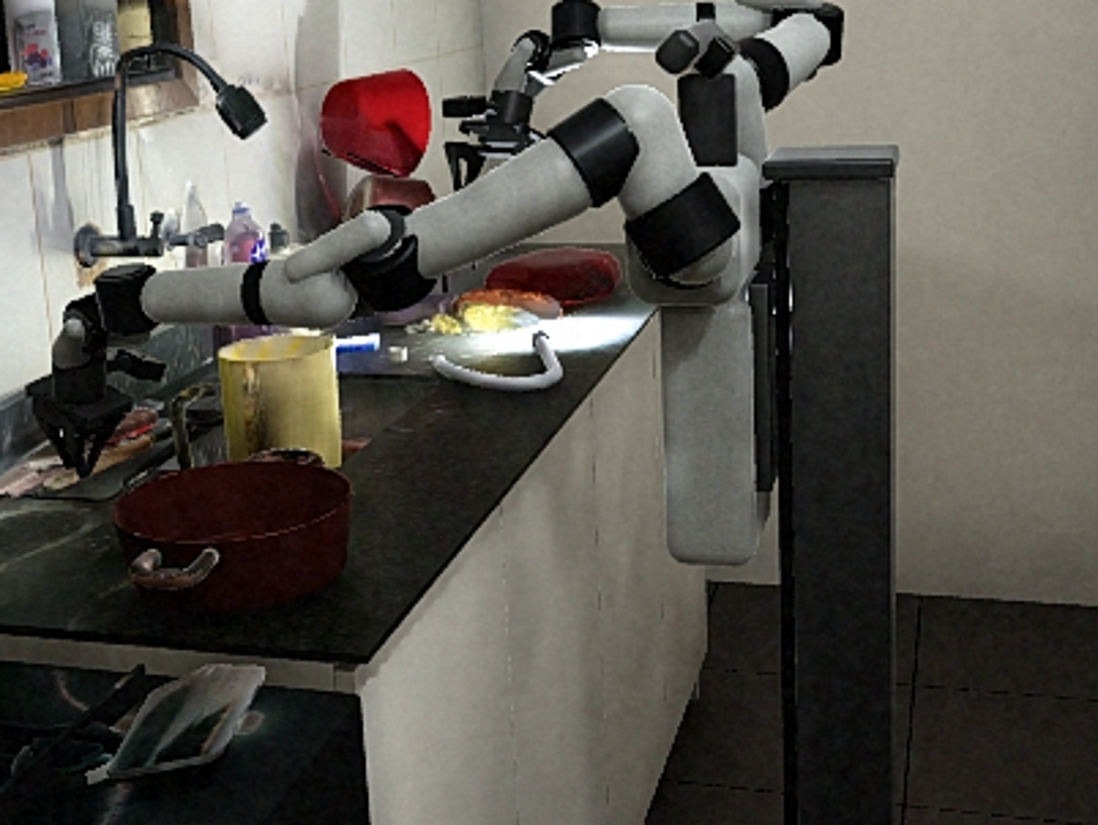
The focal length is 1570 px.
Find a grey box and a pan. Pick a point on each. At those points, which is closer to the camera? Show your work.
Grey box: pixel (94, 1), depth ≈ 202.0 cm
Pan: pixel (203, 544), depth ≈ 132.7 cm
Compare the depths: 132.7 < 202.0
Closer to the camera: pan
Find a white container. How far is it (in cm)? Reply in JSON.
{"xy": [36, 64], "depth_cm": 196.9}
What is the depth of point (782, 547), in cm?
164.0
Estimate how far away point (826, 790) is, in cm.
167.3
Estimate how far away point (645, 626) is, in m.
2.472
